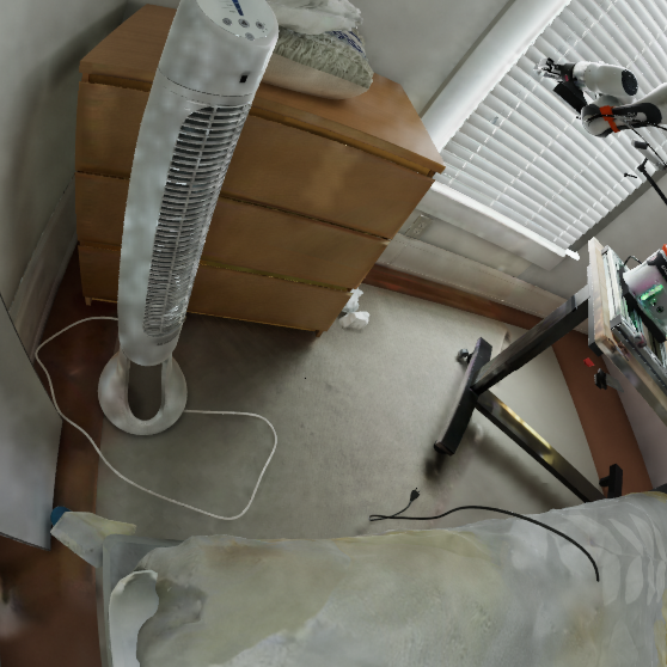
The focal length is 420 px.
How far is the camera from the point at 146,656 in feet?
0.942

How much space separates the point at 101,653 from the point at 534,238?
6.830ft

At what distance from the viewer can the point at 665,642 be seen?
1.726ft

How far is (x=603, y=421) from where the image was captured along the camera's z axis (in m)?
2.083

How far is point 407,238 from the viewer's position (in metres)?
1.747

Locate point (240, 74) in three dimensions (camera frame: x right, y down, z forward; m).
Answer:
(-0.106, -0.285, 0.390)

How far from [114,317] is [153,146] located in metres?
0.857

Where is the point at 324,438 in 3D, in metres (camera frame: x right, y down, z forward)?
(-0.029, 0.319, 1.242)

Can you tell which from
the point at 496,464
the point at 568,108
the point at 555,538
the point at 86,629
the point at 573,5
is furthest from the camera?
the point at 496,464

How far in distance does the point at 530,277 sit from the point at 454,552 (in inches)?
74.32

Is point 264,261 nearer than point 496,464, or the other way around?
point 264,261

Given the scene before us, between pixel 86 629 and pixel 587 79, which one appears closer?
pixel 86 629

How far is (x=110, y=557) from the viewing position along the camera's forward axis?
0.458 metres

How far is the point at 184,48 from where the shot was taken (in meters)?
0.352

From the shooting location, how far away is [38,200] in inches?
31.21

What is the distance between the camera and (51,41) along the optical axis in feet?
1.693

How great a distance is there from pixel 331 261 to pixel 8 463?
2.953 ft
